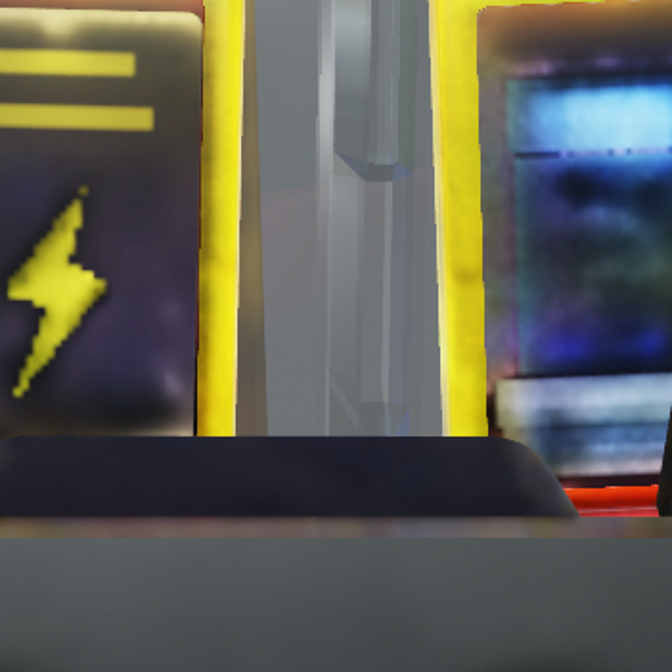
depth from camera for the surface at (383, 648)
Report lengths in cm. about 5.2cm
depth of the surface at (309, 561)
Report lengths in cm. about 5.1cm
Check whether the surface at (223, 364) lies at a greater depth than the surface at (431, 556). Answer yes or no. yes
